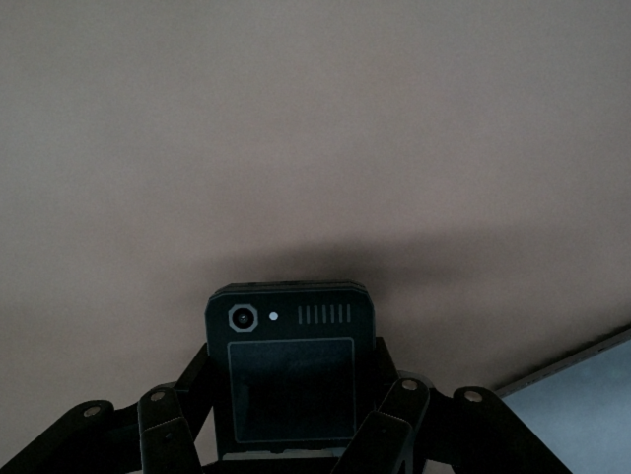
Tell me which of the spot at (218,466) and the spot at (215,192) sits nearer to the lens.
The spot at (218,466).
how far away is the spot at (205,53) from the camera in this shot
About 16.1 centimetres.
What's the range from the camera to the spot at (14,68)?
About 16.4 centimetres.
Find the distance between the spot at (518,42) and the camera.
About 15.8 centimetres.
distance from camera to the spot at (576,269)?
About 17.7 centimetres.
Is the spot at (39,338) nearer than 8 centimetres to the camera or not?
No.
